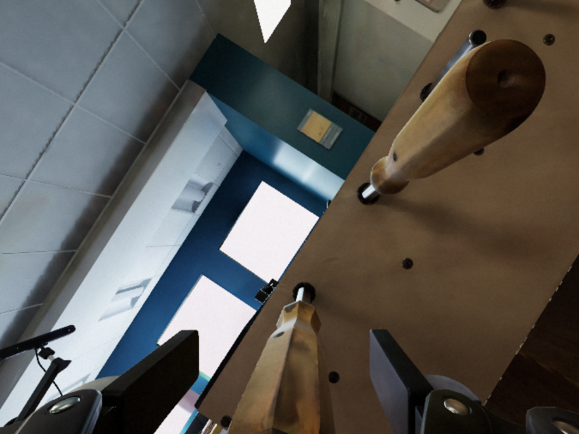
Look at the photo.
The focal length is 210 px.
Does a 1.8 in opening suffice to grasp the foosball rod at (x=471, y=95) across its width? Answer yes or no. Yes
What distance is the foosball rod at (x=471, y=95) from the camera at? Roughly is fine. 3 in
